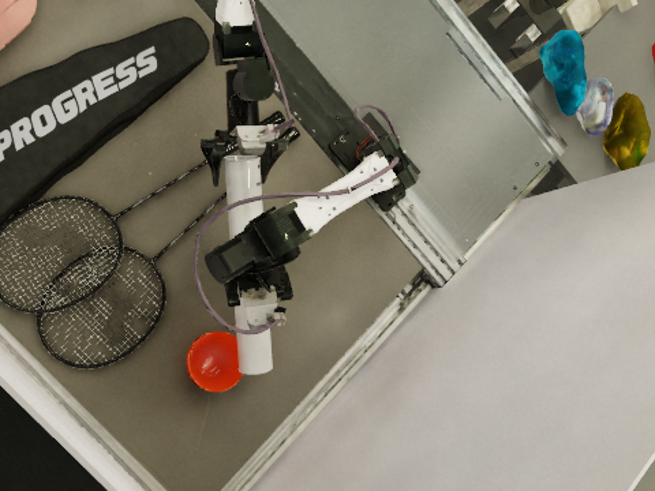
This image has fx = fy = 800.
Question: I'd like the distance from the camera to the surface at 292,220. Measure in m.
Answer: About 1.28 m

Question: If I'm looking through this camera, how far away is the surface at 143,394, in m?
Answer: About 1.57 m

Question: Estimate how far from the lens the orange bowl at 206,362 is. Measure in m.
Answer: About 1.60 m

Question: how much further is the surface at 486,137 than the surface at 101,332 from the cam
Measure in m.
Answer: About 0.35 m

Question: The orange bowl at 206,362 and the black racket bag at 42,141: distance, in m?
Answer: About 0.52 m

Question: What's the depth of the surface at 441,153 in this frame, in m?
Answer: About 1.86 m

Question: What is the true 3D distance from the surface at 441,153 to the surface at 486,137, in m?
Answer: About 0.13 m

